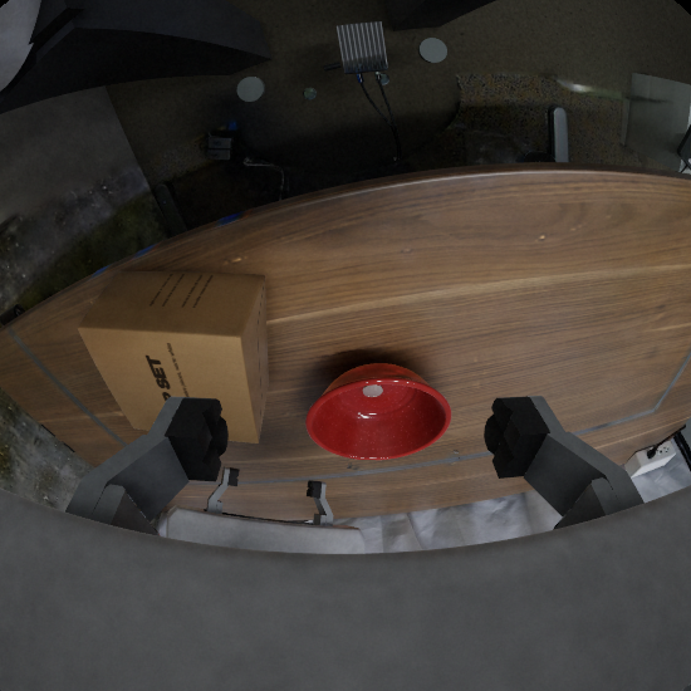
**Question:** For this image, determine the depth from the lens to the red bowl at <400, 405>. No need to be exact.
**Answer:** Roughly 43 centimeters.

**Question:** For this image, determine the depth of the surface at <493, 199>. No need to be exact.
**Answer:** Roughly 24 centimeters.

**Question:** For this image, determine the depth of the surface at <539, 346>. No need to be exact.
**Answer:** Roughly 36 centimeters.

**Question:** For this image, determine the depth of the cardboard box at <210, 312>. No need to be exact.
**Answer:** Roughly 25 centimeters.

